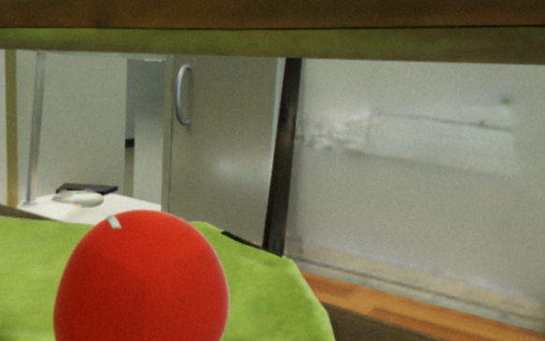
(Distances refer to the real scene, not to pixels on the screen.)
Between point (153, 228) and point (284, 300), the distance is 0.090 m.
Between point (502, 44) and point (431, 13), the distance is 0.042 m.
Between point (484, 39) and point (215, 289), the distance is 0.113 m.
